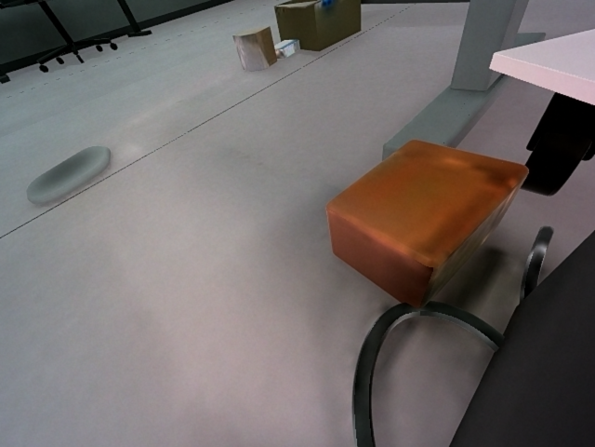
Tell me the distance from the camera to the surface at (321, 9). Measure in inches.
29.7
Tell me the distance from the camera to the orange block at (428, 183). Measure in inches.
7.7
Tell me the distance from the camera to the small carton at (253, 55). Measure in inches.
30.4
